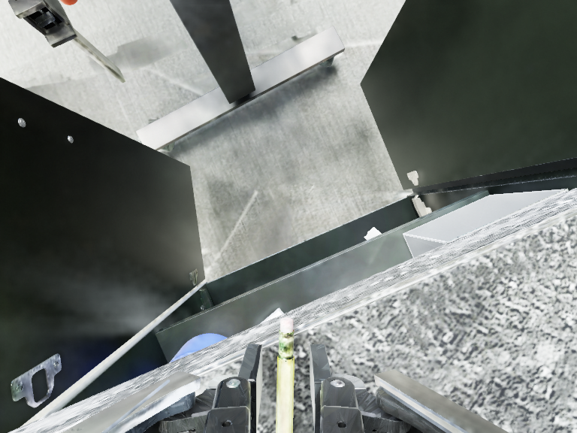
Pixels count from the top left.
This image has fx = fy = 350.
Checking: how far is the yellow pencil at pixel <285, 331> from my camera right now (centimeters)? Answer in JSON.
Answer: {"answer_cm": 16.2}
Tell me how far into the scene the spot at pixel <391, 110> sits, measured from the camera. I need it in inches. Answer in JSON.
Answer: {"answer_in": 30.9}
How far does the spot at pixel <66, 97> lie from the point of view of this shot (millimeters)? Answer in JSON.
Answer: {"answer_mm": 1027}
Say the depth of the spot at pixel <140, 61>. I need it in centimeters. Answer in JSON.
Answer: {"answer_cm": 102.5}
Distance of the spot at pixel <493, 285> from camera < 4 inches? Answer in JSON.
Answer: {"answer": false}
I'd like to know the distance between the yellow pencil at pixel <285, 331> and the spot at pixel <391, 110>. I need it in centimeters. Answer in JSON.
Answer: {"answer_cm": 73.0}
